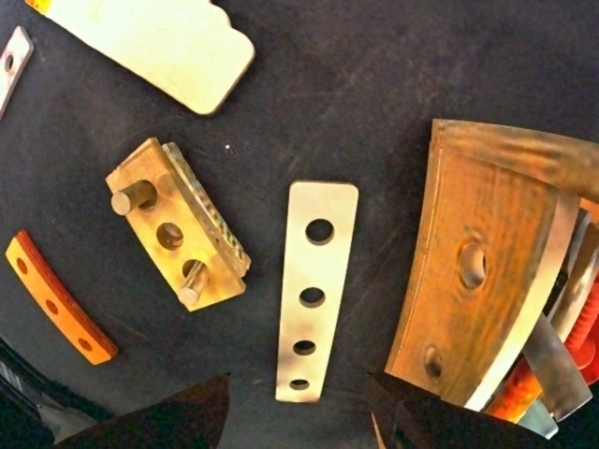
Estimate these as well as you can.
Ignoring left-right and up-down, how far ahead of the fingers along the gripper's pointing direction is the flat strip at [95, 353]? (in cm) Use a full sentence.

Along the tool axis, the flat strip at [95, 353] sits beyond the tool tip by 4.2cm.

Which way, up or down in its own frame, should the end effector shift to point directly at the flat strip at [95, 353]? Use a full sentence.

In the gripper's frame, pointing straight at the flat strip at [95, 353] requires the gripper to move down.

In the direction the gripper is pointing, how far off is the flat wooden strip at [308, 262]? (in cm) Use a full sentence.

Measured along the approach axis, the fingertips are short of the flat wooden strip at [308, 262] by 3.9cm.

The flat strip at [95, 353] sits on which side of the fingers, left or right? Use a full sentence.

The lateral correction needed for the flat strip at [95, 353] is to the left.

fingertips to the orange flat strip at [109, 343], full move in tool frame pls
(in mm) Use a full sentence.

Using the gripper's own axes, the move from the fingertips to the orange flat strip at [109, 343] is 133mm to the left, 35mm down and 49mm forward.

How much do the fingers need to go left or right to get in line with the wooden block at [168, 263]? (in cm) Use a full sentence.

Lining my fingers up with the wooden block at [168, 263] takes a sideways move of 5.5cm to the left.

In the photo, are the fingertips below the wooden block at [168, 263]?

Yes.

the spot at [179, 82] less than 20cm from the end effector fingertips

Yes

